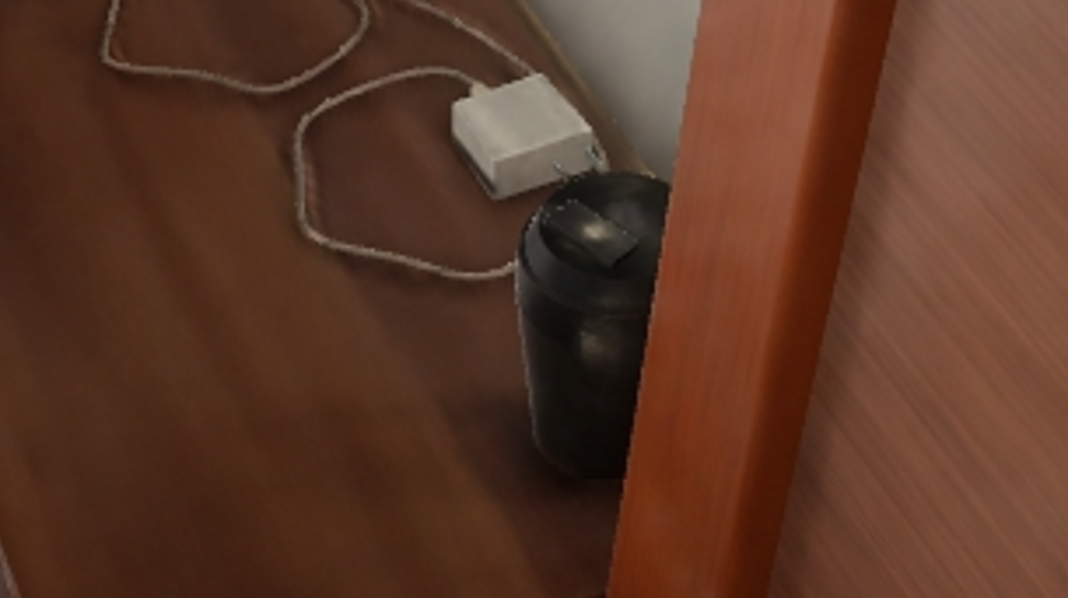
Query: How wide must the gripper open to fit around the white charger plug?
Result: 7 cm
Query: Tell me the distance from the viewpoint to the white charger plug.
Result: 126 cm
